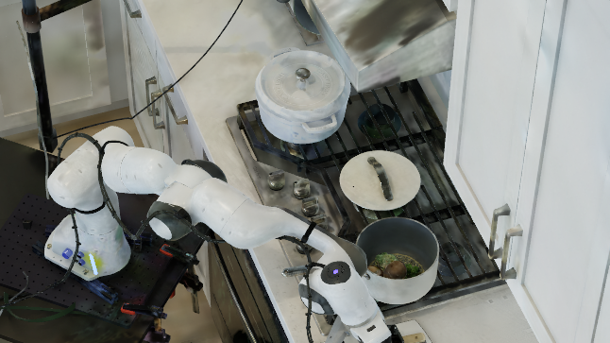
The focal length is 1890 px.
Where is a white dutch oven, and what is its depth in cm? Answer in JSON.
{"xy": [325, 126], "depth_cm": 473.4}
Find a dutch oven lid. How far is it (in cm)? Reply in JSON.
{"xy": [285, 95], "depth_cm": 478.0}
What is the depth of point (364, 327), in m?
4.252
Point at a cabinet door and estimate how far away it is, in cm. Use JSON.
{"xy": [485, 105], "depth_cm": 378.2}
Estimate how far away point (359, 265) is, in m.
4.304
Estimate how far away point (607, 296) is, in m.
3.399
